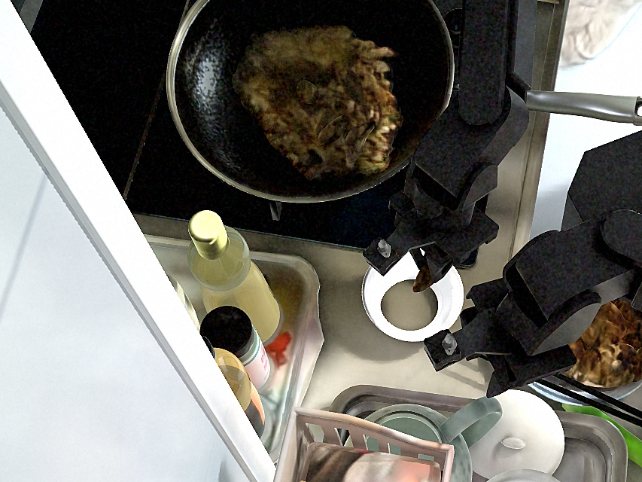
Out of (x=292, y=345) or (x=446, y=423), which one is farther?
(x=292, y=345)

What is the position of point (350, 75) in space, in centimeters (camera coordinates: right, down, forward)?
(3.5, -19.7, 139.1)

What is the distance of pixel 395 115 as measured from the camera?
4.469 feet

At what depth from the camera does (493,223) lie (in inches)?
46.95

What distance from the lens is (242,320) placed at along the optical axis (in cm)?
121.7

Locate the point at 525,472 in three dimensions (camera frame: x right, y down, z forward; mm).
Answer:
(207, 234, 1173)

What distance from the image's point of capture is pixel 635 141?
6.678ft

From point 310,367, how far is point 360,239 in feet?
0.569

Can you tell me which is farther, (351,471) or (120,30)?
(120,30)

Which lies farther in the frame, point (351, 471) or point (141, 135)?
point (141, 135)

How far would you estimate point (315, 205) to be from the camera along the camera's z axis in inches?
55.50

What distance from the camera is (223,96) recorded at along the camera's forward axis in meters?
1.386

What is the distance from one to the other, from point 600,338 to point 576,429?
103mm

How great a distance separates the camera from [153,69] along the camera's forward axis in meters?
1.496

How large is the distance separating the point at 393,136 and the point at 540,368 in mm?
404

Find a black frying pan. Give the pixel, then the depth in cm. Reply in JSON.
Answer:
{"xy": [199, 86], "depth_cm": 136.7}

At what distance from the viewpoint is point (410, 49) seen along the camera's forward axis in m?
1.375

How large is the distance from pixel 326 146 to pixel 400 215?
7.55 inches
